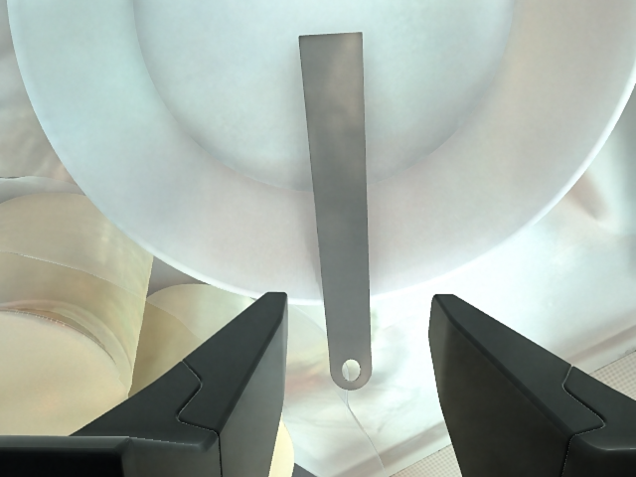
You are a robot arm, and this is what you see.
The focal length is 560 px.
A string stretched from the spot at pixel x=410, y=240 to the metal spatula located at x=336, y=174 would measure 3.2 cm.
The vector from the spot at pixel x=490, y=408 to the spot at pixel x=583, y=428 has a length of 2.0 cm.
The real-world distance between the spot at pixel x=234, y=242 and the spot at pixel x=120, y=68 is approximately 5.7 cm.
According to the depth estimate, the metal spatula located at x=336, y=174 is 16.3 cm from the camera.
